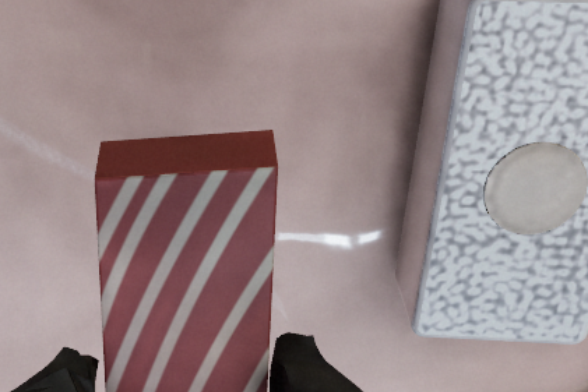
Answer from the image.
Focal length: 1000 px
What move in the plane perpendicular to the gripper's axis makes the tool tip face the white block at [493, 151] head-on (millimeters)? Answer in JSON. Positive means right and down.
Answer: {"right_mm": 57, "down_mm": -20}
